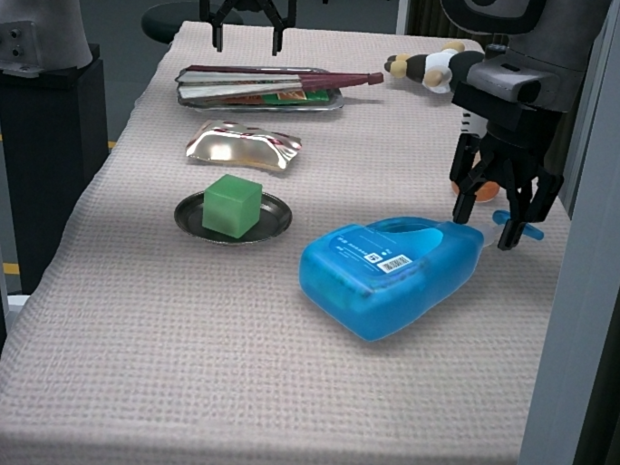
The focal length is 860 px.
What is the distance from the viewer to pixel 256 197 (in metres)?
1.04

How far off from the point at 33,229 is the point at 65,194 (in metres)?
0.10

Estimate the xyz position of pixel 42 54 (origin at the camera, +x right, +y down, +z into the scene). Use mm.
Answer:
(-435, -289, 1409)

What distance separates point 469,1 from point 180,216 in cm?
42.4

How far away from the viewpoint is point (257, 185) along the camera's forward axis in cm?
104.1

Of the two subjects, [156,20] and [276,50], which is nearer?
[276,50]

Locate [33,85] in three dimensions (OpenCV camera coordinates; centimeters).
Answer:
(-45.4, -24.1, 142.4)

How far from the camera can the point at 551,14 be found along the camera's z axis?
883 mm

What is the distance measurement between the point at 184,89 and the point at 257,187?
1.264ft

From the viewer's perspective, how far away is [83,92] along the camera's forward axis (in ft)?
4.82

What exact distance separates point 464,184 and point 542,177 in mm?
101

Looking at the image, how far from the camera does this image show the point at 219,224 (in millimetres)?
1031

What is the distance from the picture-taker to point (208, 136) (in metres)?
1.20

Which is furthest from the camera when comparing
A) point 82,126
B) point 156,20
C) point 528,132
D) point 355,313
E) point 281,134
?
point 156,20

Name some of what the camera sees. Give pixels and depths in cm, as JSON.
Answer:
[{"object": "blue detergent bottle", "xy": [426, 258], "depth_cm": 89.8}, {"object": "shiny packet", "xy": [255, 150], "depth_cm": 119.2}, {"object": "green cube", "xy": [231, 192], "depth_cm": 102.1}, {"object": "plate", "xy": [190, 224], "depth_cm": 105.3}]

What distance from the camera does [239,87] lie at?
137.1 cm

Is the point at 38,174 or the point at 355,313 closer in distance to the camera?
the point at 355,313

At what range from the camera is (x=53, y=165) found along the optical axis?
59.50 inches
